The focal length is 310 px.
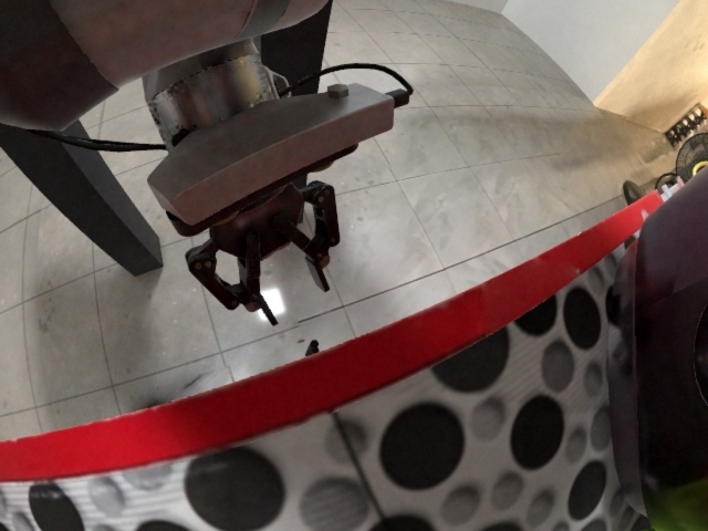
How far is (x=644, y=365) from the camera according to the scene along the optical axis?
0.102 m

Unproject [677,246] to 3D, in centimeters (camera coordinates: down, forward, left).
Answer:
(-1.0, 9.9, -16.5)

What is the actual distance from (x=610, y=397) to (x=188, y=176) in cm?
25.4

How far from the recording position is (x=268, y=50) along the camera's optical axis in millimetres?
417

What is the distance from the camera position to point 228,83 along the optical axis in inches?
6.16

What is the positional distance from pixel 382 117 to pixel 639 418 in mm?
218

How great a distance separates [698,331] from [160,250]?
3.798ft

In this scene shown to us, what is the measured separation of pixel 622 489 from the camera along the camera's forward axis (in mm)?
107

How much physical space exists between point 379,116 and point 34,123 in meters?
0.169

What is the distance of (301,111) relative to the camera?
15.6 centimetres

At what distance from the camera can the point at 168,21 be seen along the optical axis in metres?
0.069

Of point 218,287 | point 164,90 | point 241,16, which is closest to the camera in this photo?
point 241,16

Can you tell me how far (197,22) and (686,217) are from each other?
242 millimetres

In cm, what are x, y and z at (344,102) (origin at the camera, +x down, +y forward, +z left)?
(-9.2, 16.0, 0.5)

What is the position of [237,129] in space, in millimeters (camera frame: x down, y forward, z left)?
(-72, 148, 62)

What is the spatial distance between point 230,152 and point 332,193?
139 mm

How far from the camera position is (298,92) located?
0.532 m

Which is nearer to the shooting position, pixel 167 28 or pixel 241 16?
pixel 167 28

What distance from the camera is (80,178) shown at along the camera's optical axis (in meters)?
0.436

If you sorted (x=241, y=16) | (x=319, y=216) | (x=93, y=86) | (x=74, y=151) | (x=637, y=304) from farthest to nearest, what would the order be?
(x=74, y=151), (x=319, y=216), (x=637, y=304), (x=241, y=16), (x=93, y=86)

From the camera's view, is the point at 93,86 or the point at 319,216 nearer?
the point at 93,86

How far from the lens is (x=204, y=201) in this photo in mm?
131
